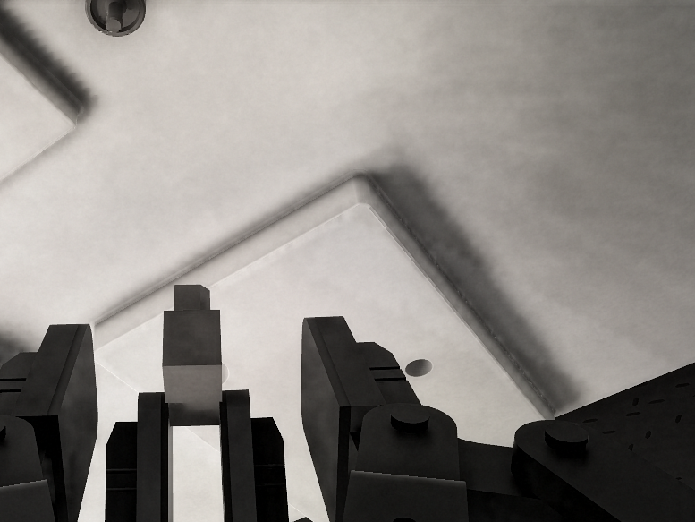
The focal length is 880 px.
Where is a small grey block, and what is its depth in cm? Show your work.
Location: (181, 325)
Edge pixels: (191, 284), (191, 426)
Size in the image = 426 - 284 = 142 px
Actual size ≈ 3.2 cm
Distance from the camera = focal length * actual size / size in the image = 880 * 3.2 / 142 = 19.8 cm
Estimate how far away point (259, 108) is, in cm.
23.8
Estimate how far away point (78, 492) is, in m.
0.137
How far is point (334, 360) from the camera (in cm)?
13.6
